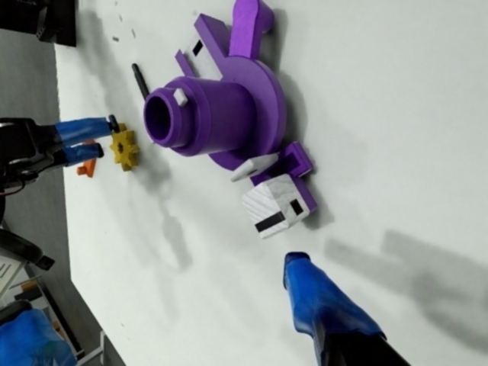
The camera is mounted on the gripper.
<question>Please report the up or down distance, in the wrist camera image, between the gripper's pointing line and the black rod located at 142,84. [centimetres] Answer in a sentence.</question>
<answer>Jog 6.8 centimeters up.</answer>
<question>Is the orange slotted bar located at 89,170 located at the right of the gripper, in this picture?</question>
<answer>No.</answer>
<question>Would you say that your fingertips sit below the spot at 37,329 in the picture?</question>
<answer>No.</answer>
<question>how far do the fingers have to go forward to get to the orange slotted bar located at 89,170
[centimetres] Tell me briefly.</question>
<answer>Around 30.9 centimeters to go.</answer>
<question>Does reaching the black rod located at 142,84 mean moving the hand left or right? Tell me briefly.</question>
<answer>Left for the black rod located at 142,84.</answer>
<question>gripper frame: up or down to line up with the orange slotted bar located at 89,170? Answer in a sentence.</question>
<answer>Move down.</answer>
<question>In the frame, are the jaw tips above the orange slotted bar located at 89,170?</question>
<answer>No.</answer>
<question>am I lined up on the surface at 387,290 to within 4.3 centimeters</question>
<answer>No.</answer>
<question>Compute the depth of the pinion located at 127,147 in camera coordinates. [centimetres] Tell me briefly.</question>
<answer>Roughly 31.6 centimeters from the viewpoint.</answer>
